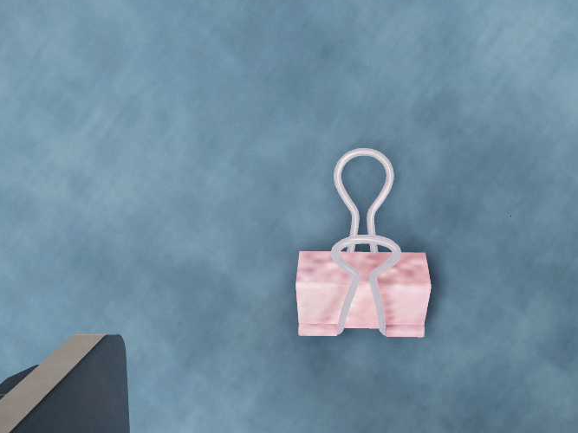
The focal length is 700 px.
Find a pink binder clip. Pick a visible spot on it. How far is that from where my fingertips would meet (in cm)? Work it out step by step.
Where the fingertips would meet: at (380, 379), depth ≈ 11.9 cm
Pink binder clip: at (368, 294), depth ≈ 16.5 cm
Forward = object depth − fingertip depth = 16.5 − 11.9 = 4.6 cm
Right of the fingertips ≈ 0.0 cm
Down from the fingertips ≈ -0.8 cm
Distance = √(forward² + right² + down²) = √(4.6² + 0.0² + (-0.8)²) = 4.7 cm
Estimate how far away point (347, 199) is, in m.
0.17
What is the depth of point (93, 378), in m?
0.10
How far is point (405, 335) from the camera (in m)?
0.17
